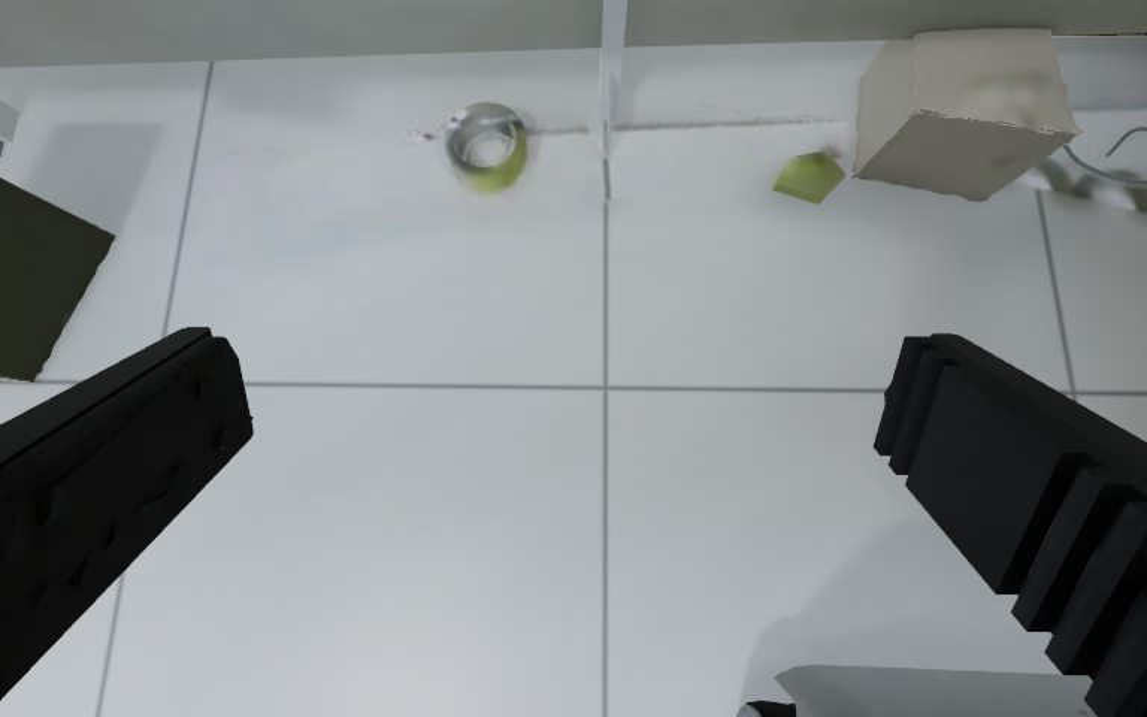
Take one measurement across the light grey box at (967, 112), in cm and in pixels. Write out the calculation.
Physical size: about 21.5 cm
Edges: (967, 29), (967, 199)
Size in the image = 199 - 29 = 170 px
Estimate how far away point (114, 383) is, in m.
0.06
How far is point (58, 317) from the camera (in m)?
0.74
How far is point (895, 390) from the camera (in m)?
0.07
